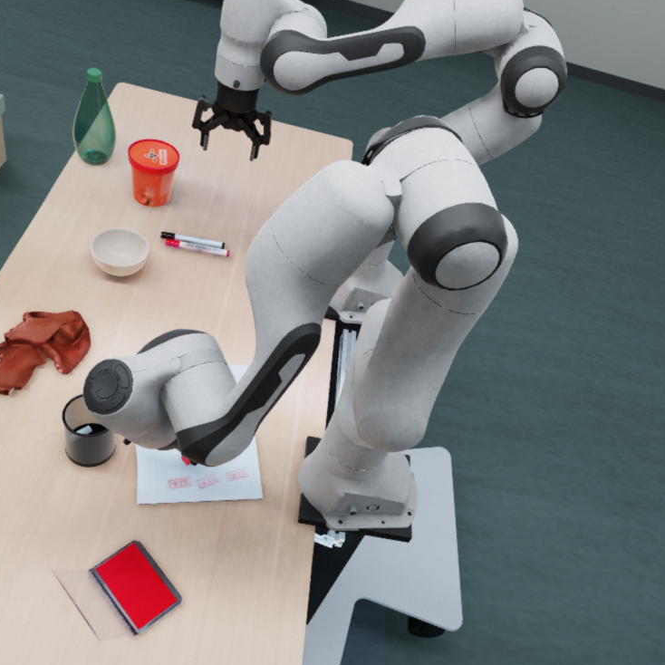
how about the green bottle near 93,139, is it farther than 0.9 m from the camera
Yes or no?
yes
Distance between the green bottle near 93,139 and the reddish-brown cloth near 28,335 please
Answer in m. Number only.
0.58
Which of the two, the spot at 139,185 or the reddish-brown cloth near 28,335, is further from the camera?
spot at 139,185
